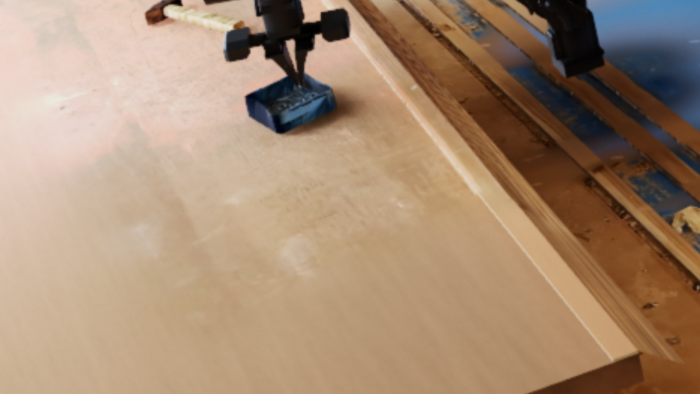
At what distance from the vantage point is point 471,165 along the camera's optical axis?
4.218 metres

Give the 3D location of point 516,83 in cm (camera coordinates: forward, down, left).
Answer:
(509.9, -19.3, -28.1)

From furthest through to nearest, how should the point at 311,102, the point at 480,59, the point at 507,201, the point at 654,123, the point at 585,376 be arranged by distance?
1. the point at 480,59
2. the point at 654,123
3. the point at 311,102
4. the point at 507,201
5. the point at 585,376

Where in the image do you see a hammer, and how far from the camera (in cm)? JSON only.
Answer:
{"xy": [185, 15], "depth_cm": 489.1}

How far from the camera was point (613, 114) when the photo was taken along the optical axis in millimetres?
4923

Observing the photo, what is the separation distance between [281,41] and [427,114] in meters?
0.244

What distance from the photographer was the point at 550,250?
395.0 centimetres

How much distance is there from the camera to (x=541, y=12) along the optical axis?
171.35 inches

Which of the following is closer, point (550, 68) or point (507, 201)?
point (507, 201)

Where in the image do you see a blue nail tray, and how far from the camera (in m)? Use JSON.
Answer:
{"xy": [297, 113], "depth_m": 4.458}

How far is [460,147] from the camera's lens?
427.5cm

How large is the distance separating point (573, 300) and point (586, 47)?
0.672 m

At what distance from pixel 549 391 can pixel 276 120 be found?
3.024 feet

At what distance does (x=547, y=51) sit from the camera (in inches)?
204.30

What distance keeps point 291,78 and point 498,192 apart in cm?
46.9

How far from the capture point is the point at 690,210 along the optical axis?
14.946ft

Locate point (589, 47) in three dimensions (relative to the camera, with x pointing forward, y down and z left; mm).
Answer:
(4398, -218, -350)

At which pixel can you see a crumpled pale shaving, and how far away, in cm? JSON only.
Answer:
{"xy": [681, 219], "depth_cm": 454.4}

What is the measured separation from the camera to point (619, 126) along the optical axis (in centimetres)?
488.0

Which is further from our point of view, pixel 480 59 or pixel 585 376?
pixel 480 59
